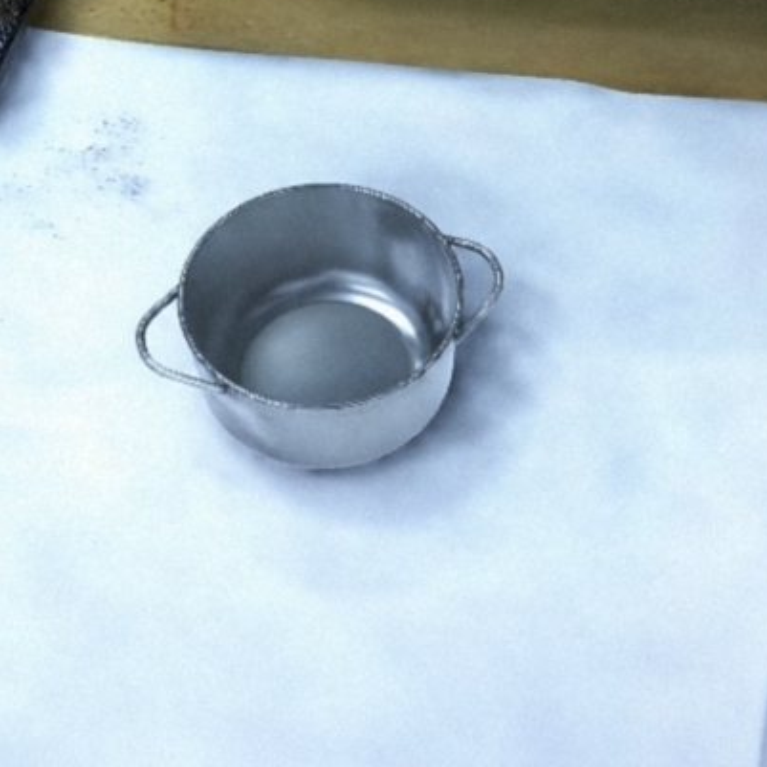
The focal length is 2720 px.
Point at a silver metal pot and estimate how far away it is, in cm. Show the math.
Position in the image: (326, 349)
Edge pixels: (191, 251), (447, 391)
Apparent size = √((447 − 191)² + (391 − 251)²) = 292 px
True size ≈ 12.7 cm
Depth = focal length × true size ÷ apparent size = 2720 × 12.7 ÷ 292 = 118.3 cm
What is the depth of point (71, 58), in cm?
133.0
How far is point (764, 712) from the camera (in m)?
1.078
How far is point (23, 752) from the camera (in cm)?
109.9
